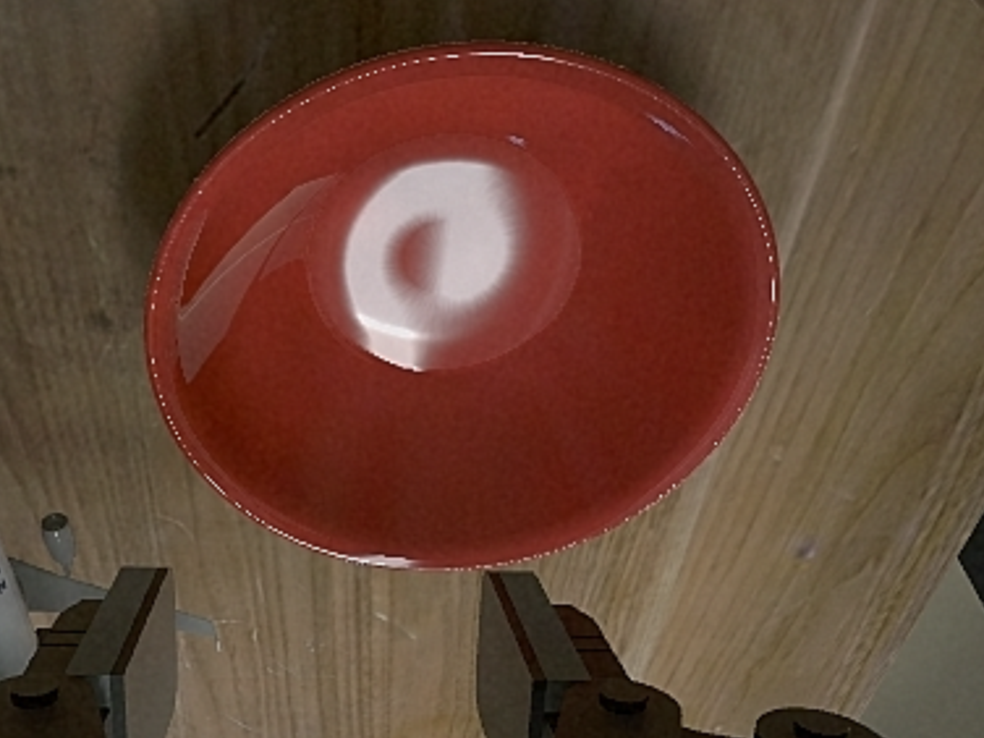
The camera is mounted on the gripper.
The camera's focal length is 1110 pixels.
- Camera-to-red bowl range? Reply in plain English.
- It's roughly 33.9 centimeters from the lens.
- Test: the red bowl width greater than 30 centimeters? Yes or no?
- No
